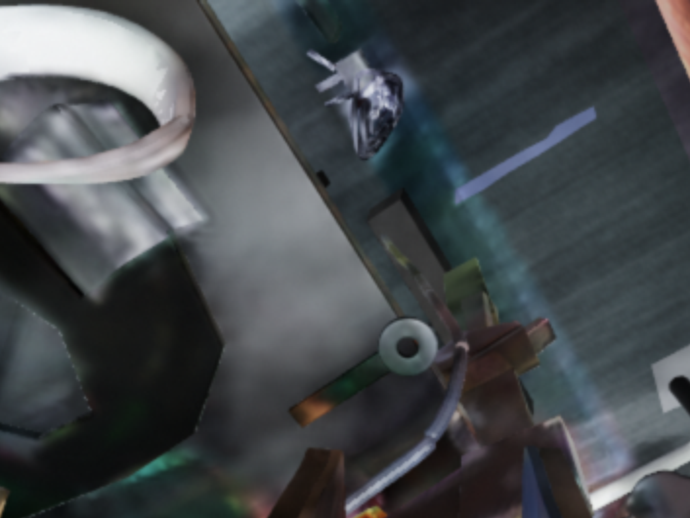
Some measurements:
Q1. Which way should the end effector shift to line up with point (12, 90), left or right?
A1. Left.

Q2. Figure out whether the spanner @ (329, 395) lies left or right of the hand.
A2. Left.

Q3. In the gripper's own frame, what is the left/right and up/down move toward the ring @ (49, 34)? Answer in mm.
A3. Left: 97 millimeters, up: 97 millimeters.

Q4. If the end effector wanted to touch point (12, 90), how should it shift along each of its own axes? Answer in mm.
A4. Left: 115 millimeters, up: 85 millimeters, forward: 64 millimeters.

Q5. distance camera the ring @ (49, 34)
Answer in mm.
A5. About 160 millimeters.

